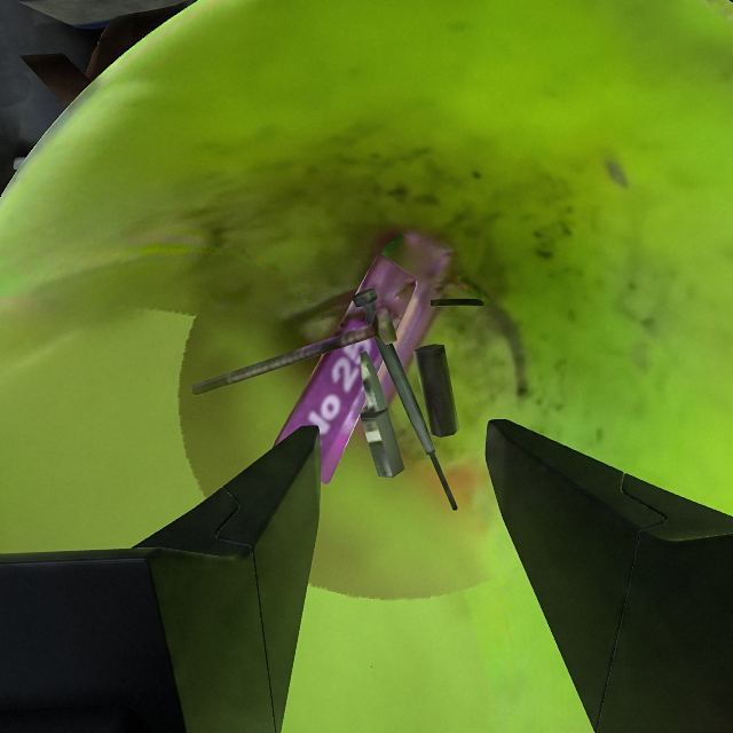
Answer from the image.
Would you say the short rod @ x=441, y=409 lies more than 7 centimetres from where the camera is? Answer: yep
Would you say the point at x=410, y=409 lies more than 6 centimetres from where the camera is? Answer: yep
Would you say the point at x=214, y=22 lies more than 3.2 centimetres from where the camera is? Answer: yep
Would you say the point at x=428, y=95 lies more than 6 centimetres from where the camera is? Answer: yep
